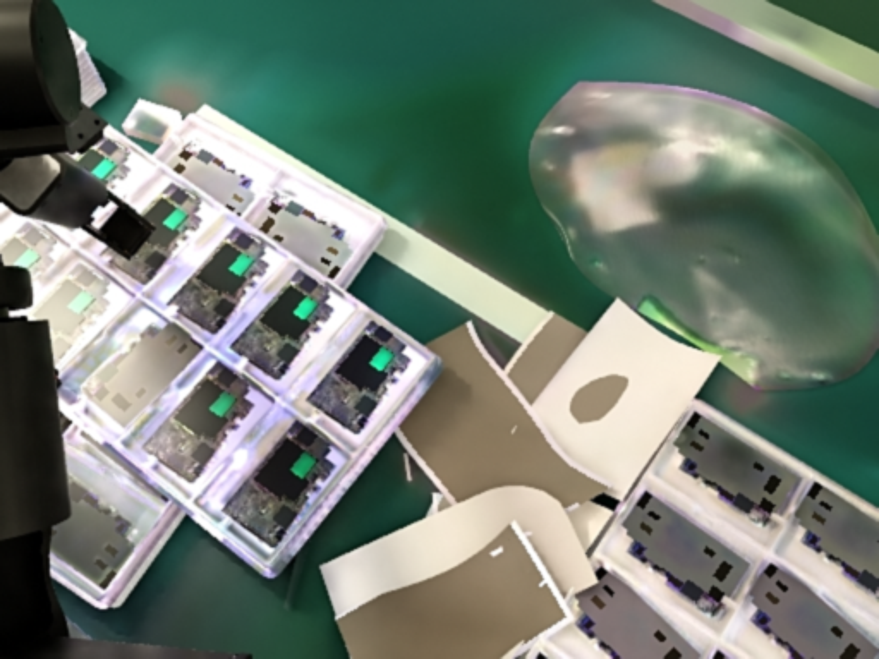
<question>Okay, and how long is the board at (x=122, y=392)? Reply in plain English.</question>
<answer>Along its longest axis, the board at (x=122, y=392) measures 9.0 cm.</answer>
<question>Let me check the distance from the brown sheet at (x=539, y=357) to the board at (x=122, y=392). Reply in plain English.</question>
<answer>The distance from the brown sheet at (x=539, y=357) to the board at (x=122, y=392) is 35.6 cm.</answer>
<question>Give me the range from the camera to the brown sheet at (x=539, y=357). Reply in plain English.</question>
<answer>Along the camera's viewing axis, the brown sheet at (x=539, y=357) is 80.7 cm out.</answer>
